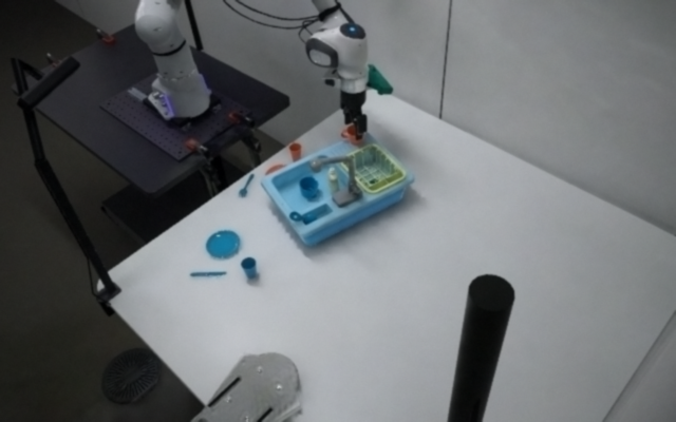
Taking depth into account, the point at (x=88, y=206) and the yellow-green dish rack seen at (x=389, y=181) are 1.71 m apart.
Taking depth into account, the blue plate seen at (x=231, y=241) and the grey toy faucet seen at (x=348, y=196) are 0.37 m apart.
Taking depth into account, the point at (x=107, y=206) and the point at (x=143, y=228) are 0.23 m apart.
Taking depth into account, the point at (x=573, y=94) and the point at (x=525, y=189) are 0.32 m apart.
Taking depth into account, the point at (x=235, y=174) and the point at (x=151, y=344) are 1.19 m apart.
From where the picture was taken, the yellow-green dish rack seen at (x=389, y=181) is about 1.66 m away.
As far as I can tell, the grey toy faucet seen at (x=348, y=196) is 1.59 m from the camera.
